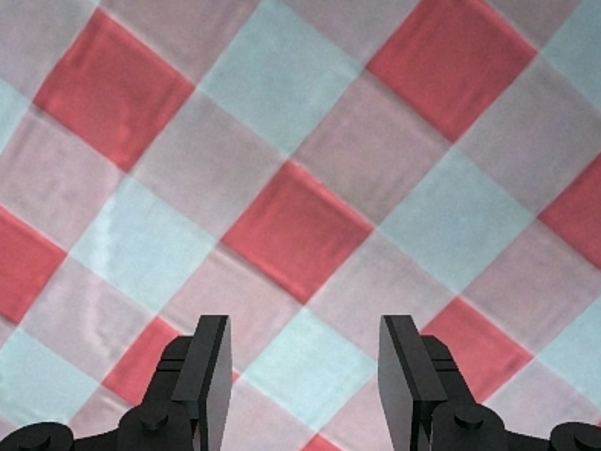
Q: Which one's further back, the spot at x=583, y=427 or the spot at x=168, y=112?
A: spot at x=168, y=112
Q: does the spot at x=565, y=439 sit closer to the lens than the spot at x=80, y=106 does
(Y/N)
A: Y
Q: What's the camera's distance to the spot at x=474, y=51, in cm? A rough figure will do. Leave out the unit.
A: 20
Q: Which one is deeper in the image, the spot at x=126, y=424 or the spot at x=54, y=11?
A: spot at x=54, y=11
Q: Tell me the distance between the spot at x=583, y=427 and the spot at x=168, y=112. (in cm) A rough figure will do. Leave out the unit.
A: 16
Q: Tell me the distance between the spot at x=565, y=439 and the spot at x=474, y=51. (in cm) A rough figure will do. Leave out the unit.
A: 13
